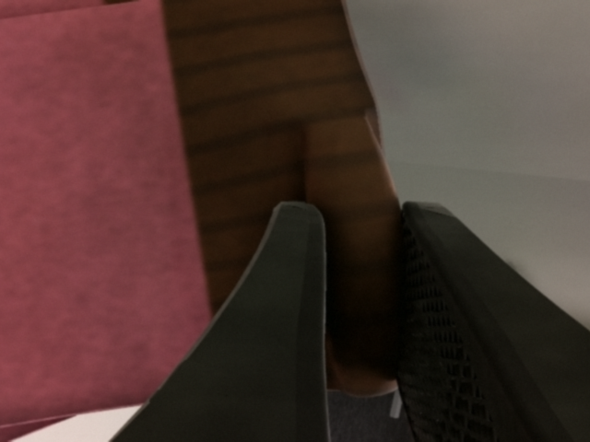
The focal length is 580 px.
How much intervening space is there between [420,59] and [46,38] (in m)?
0.727

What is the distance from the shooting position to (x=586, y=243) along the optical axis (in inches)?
60.47

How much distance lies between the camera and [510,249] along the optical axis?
1.862 metres

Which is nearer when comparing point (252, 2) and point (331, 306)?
point (331, 306)

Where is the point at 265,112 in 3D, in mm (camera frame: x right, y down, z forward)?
(-5, -18, 97)

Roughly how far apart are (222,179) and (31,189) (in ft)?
0.116

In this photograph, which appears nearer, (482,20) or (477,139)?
(482,20)

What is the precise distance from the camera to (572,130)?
2.866 ft

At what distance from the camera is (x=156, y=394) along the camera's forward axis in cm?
4.5

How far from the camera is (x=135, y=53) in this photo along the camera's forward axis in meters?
0.104

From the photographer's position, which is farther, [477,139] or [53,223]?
[477,139]

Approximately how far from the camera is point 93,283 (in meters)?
0.108

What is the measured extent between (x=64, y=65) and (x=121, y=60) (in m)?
0.010

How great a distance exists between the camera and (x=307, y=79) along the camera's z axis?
0.322 feet

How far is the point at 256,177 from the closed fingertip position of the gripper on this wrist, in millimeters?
23

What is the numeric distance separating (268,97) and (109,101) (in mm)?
30

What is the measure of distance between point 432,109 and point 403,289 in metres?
0.893

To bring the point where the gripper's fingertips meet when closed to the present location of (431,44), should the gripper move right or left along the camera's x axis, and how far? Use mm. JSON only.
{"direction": "right", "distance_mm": 162}

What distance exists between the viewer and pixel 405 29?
0.710m

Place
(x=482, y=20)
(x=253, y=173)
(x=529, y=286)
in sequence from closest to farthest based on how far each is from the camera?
(x=529, y=286), (x=253, y=173), (x=482, y=20)

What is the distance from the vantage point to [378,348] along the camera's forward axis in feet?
0.260

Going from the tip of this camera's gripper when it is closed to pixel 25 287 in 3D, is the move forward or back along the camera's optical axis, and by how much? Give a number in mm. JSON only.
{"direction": "forward", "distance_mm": 20}

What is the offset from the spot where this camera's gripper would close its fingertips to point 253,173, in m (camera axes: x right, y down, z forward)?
(-0.016, -0.013, 0.011)

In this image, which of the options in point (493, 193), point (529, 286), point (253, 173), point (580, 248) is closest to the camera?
point (529, 286)

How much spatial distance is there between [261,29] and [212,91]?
0.55 inches

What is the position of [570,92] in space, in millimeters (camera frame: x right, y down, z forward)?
(358, -167, 762)

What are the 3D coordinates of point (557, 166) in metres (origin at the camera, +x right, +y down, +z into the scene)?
(0.464, -0.097, 1.036)
